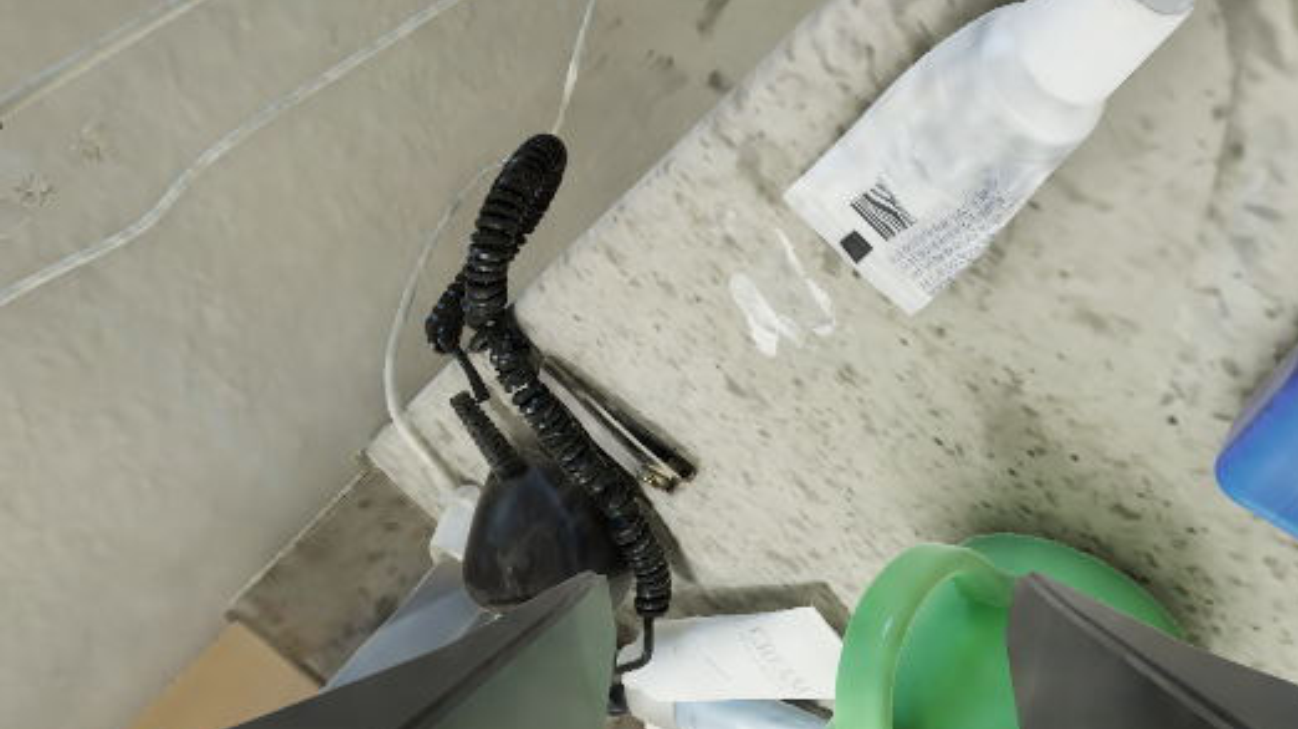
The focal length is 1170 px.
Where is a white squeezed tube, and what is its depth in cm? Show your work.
Pixel: (896, 180)
Opposite edges: (890, 88), (1015, 213)
Size in pixels = sqrt((1015 - 890)^2 + (213 - 88)^2) = 177 px
True size: about 3.0 cm
Depth = focal length * true size / size in pixels = 1170 * 3.0 / 177 = 19.8 cm
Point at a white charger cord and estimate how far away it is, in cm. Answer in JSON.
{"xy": [60, 269], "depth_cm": 41.9}
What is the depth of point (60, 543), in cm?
45.3
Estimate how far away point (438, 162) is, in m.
0.58
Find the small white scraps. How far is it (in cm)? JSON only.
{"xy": [762, 294], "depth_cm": 27.1}
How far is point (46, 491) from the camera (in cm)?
45.5
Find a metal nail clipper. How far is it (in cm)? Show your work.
Pixel: (598, 421)
Opposite edges: (539, 373), (687, 487)
Size in pixels = sqrt((687 - 539)^2 + (487 - 373)^2) = 187 px
True size: about 5.6 cm
Depth = focal length * true size / size in pixels = 1170 * 5.6 / 187 = 35.0 cm
